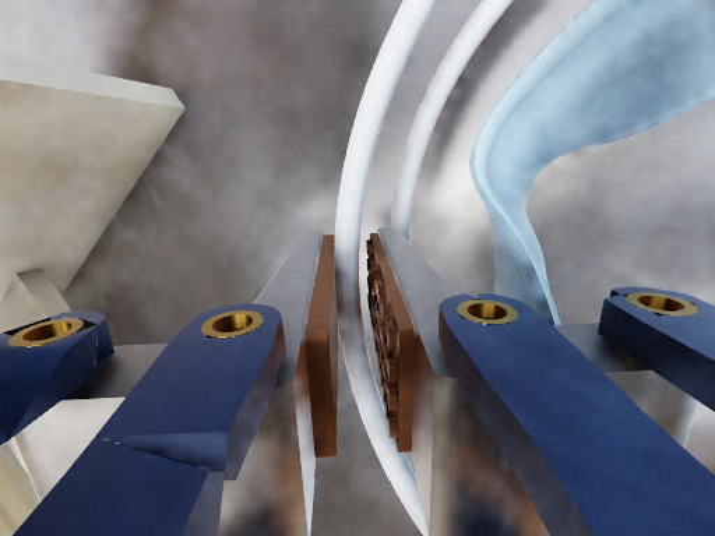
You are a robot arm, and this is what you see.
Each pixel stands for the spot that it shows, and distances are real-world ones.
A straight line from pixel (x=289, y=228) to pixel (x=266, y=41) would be 2.8 inches long.
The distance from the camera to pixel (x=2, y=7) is 7.9 inches.
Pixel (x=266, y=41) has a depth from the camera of 5.8 inches.
